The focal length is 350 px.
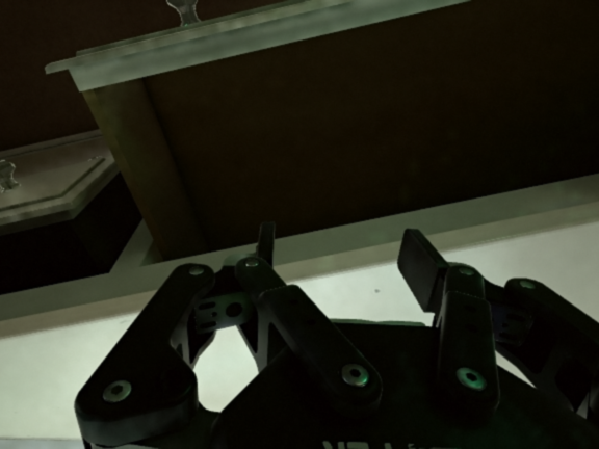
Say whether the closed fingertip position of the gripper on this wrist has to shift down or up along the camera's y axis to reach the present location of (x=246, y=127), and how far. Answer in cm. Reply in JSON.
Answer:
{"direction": "up", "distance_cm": 12.9}

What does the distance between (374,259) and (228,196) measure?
276mm

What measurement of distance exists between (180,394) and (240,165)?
407 millimetres

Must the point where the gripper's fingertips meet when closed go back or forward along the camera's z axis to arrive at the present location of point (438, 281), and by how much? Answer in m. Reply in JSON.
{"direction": "back", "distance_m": 0.039}

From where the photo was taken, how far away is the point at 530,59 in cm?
42.3

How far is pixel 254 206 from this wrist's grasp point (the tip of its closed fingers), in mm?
328

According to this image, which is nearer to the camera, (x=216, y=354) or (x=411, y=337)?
(x=411, y=337)

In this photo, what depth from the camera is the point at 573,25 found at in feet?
1.34

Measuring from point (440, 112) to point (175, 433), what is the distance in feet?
1.53

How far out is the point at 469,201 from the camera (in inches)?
13.52

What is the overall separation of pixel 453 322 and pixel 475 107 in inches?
17.10

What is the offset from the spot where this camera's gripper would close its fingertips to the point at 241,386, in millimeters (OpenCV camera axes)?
(-71, 141, 141)

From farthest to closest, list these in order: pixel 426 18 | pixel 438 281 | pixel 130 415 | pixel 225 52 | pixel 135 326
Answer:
pixel 426 18, pixel 225 52, pixel 438 281, pixel 135 326, pixel 130 415

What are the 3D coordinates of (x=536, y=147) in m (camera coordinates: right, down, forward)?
(0.321, -0.105, 0.482)

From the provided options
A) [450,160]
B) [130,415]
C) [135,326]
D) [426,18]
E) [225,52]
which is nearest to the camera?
[130,415]

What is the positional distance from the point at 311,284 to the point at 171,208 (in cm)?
22.4

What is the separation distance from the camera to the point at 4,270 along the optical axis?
0.50 metres

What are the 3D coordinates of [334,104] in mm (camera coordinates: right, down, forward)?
(42, -148, 428)

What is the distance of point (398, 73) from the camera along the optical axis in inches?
16.40

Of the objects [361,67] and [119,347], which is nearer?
[119,347]

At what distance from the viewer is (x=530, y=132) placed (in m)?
0.47

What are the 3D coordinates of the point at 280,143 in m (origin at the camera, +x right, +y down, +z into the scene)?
(-0.026, -0.104, 0.447)

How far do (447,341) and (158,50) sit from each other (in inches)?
11.46

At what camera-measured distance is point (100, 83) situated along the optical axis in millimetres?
280

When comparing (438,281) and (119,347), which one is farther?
(438,281)

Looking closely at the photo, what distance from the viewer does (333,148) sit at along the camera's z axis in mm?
456

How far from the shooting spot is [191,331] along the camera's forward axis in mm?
116
